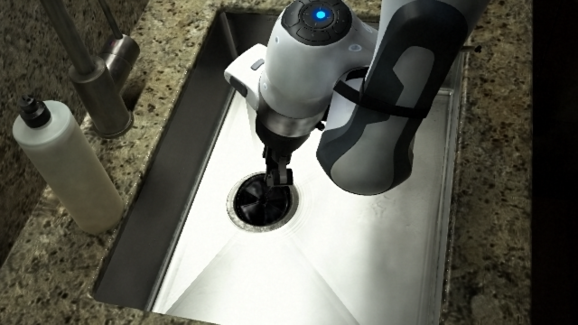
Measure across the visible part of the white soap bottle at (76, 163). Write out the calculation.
Physical span: about 6.0 cm
Edge pixels: (47, 182), (95, 153)
Span in the image = sqrt((95 - 47)^2 + (182 - 153)^2) = 56 px
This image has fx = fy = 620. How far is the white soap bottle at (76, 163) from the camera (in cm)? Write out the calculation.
Distance from the camera = focal length * physical span / span in the image = 620 * 6.0 / 56 = 66.4 cm
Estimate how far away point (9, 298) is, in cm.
71.6
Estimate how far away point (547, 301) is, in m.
1.535
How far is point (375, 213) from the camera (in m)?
0.919
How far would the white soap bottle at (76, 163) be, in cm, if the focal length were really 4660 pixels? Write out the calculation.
Distance from the camera = focal length * physical span / span in the image = 4660 * 6.0 / 56 = 499.3 cm
